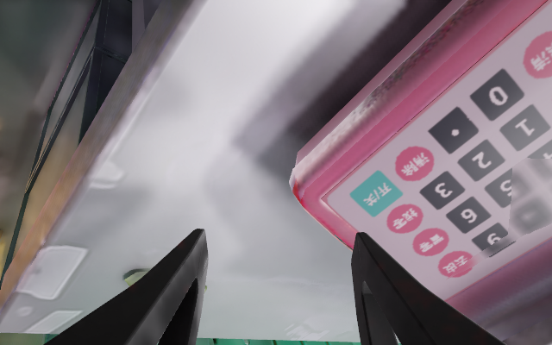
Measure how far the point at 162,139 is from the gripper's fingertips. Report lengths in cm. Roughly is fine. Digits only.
8

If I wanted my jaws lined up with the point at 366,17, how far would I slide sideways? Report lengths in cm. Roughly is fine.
right: 3

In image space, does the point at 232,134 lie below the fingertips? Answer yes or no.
No

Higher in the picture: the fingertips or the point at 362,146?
The point at 362,146

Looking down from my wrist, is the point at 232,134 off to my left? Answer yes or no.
Yes

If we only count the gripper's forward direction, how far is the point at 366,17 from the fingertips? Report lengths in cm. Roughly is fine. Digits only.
7

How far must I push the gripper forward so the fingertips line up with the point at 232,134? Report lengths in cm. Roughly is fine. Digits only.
7

